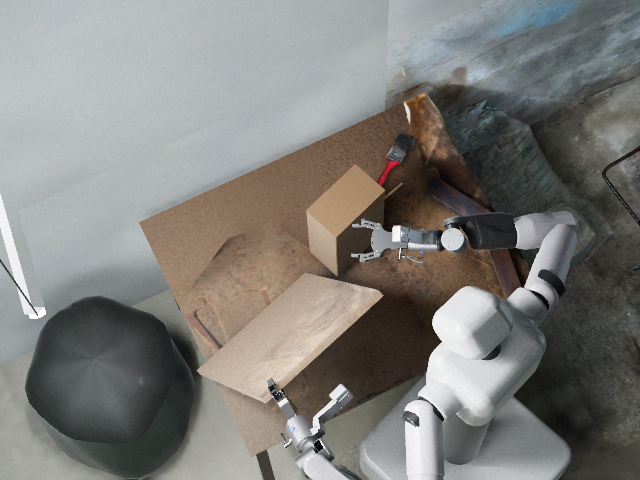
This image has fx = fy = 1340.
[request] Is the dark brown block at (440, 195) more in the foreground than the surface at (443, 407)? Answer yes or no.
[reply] no
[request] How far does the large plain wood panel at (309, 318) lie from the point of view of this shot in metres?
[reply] 3.56
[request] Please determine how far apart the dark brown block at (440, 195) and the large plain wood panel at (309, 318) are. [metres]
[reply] 0.66
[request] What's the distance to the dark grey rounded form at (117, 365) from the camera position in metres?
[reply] 3.95
